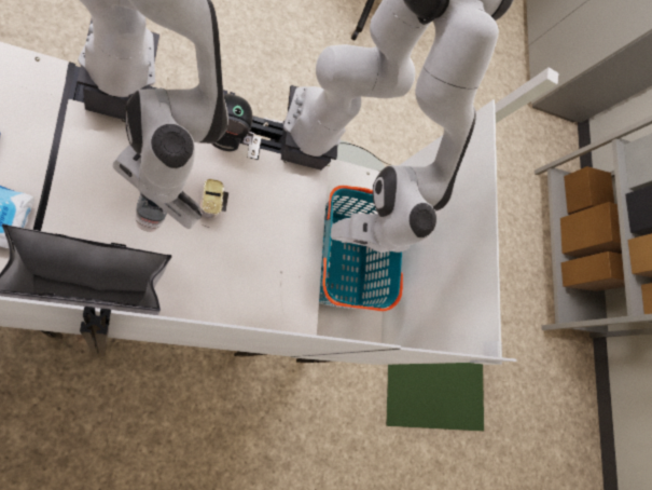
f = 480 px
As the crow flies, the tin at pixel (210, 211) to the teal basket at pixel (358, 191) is 0.48 m.
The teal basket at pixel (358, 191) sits 1.54 m from the camera.
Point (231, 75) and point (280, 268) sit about 1.40 m from each other.
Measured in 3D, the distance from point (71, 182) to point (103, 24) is 0.43 m.
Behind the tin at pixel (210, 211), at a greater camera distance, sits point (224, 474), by 0.63 m.
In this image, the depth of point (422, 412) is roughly 2.41 m.
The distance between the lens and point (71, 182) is 1.22 m.
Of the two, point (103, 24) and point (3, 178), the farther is point (3, 178).
